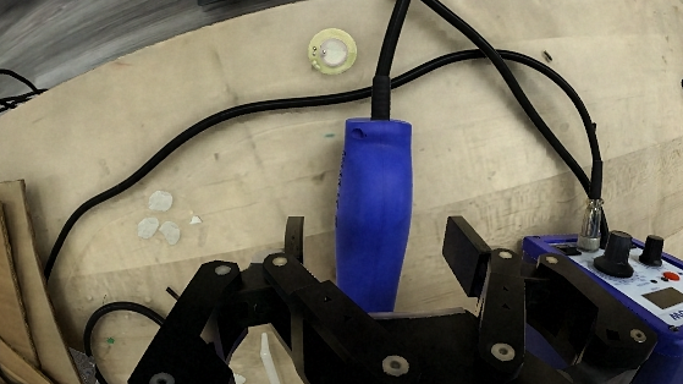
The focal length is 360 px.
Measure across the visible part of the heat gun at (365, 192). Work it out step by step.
Physical size ≈ 3.6 cm
Edges: (337, 190), (412, 197)
Size in the image = √((412 - 337)² + (197 - 190)²) = 75 px
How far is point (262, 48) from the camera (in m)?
0.192
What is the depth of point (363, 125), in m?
0.156
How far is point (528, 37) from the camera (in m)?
0.191
